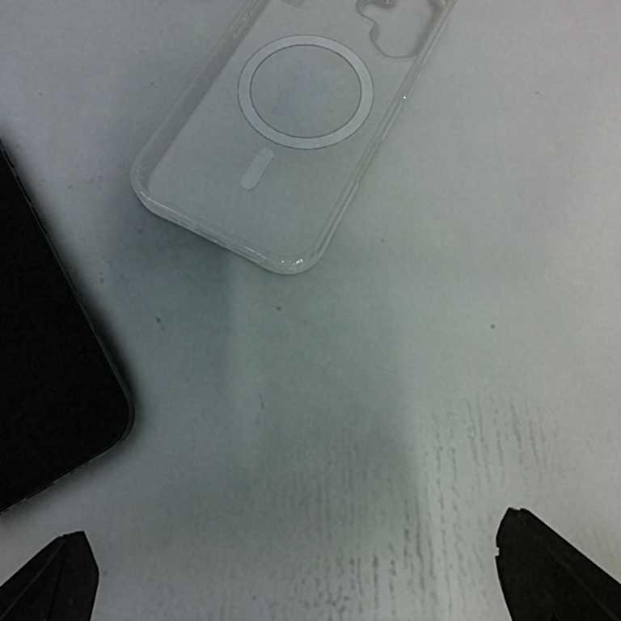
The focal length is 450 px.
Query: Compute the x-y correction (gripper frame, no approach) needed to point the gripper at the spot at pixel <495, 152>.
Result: Right by 8.6 centimeters and up by 6.0 centimeters
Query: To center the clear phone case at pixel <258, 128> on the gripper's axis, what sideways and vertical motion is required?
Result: Left by 1.0 centimeters and up by 6.9 centimeters
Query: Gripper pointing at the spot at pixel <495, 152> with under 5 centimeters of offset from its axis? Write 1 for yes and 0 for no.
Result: 0
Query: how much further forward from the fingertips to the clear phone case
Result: 13.2 centimeters
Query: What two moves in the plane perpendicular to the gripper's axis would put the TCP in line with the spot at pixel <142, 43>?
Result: Left by 5.8 centimeters and up by 10.0 centimeters
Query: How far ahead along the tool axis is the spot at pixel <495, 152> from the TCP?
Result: 12.8 centimeters
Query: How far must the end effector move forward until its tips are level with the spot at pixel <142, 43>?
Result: 16.2 centimeters
